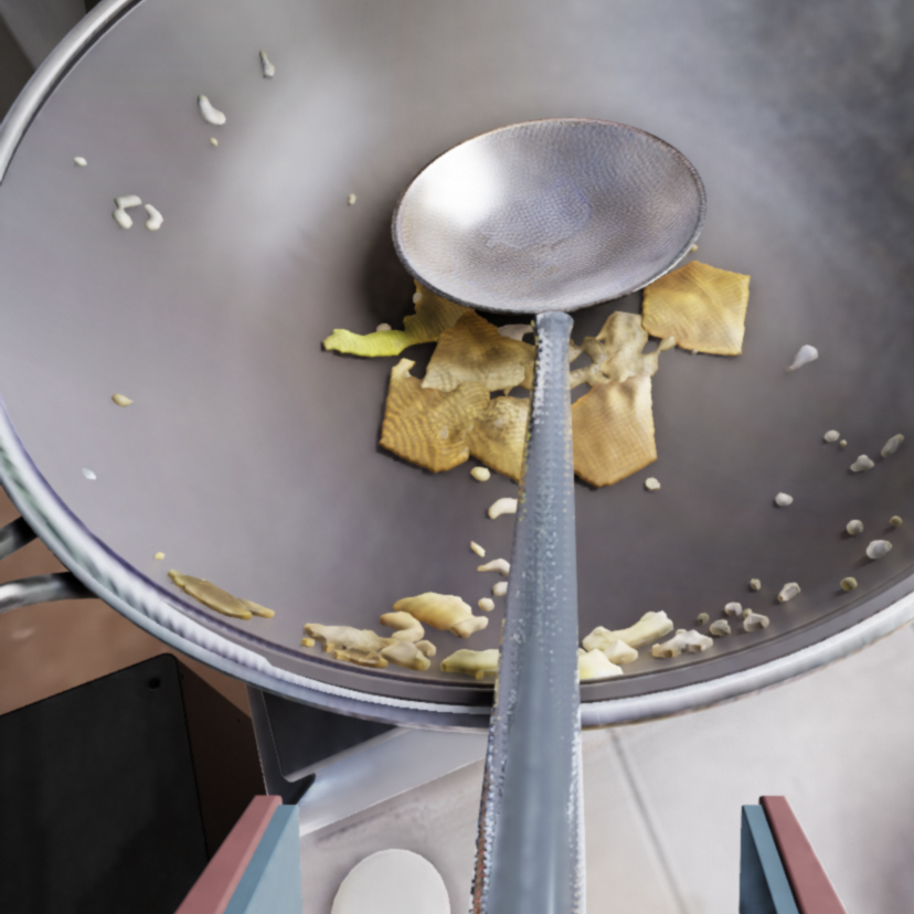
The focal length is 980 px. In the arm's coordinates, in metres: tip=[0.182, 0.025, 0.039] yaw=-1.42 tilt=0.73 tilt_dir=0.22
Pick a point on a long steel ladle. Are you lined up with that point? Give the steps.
Long steel ladle: at (596, 205)
Spot straight below the gripper: (532, 843)
Gap right in the picture ~ 0.012 m
Gap up in the picture ~ 0.268 m
Picture right, in the arm's axes = (cos(yaw), sin(yaw)) = (cos(-1.42), sin(-1.42)) = (0.150, -0.989)
Picture up, in the arm's axes = (-sin(yaw), cos(yaw)) = (0.989, 0.150)
Move = gap right * picture right + gap up * picture up = 0.012 * (0.150, -0.989) + 0.268 * (0.989, 0.150) = (0.267, 0.028) m
New position = tip + move = (0.182, 0.025) + (0.267, 0.028) = (0.449, 0.053) m
Length of the move = sqrt(0.267**2 + 0.028**2) = 0.268 m
Lined up (within 0.02 m)? 0.268 >= 0.02, so no
